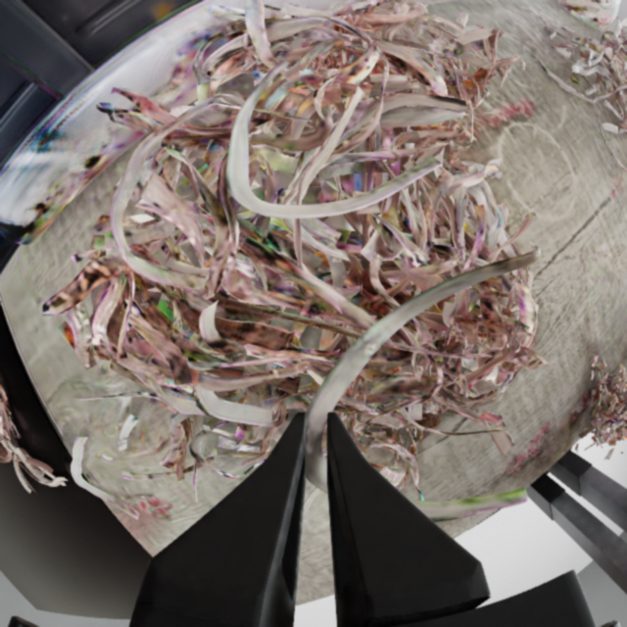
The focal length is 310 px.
Input: Can you estimate how far the narrow strip @ (328, 148) is from the bowed strip @ (336, 387) (m)? Round it.
Output: 0.11
Input: In this image, is the loose white strip @ (116, 502) over 0.65 metres away from the camera?
Output: No.
Input: Find the distance between the strips @ (30, 464) and the camera. [m] Round it.
Output: 0.27
Input: the depth at the bowed strip @ (336, 387) (m)? Round it.
Output: 0.10
Input: Which has more distance from the camera: the narrow strip @ (328, 148) or point (469, 501)?
Output: narrow strip @ (328, 148)
